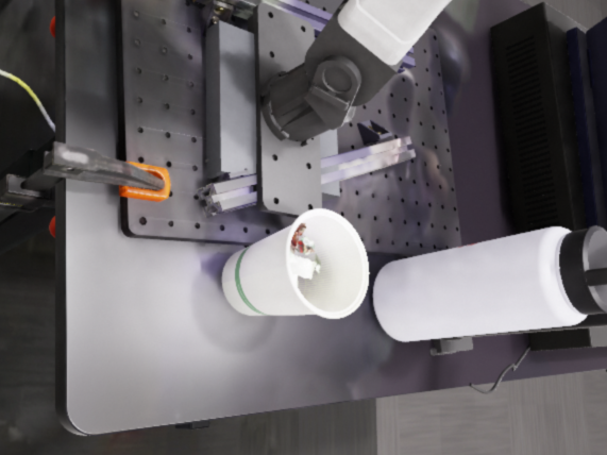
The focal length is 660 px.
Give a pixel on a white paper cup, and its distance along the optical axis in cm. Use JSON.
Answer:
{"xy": [325, 295], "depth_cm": 57.3}

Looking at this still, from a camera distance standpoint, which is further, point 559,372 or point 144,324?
point 559,372

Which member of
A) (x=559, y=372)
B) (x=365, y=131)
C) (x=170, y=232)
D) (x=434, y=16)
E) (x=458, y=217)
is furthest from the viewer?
(x=559, y=372)

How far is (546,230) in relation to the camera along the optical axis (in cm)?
58.5

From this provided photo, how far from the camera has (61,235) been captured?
19.95 inches

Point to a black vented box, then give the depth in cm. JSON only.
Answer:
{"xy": [548, 134], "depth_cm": 90.3}

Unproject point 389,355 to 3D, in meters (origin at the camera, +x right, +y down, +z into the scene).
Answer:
(0.094, 0.140, 0.710)

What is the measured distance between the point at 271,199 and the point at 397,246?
0.208m

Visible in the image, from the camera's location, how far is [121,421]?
49.9 centimetres

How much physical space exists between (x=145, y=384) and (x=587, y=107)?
0.713 metres

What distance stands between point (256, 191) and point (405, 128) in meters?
0.276

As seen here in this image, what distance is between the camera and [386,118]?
76.6cm

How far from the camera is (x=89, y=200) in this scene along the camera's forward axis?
52.0 cm

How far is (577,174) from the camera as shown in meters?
0.894

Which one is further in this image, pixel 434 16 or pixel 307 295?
pixel 307 295

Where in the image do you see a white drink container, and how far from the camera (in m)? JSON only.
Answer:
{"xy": [503, 280], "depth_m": 0.585}

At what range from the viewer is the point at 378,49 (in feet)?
1.582

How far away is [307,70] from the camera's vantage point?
0.527 m

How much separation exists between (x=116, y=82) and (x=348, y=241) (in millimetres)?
235

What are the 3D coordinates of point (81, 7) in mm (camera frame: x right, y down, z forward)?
(-182, -180, 551)
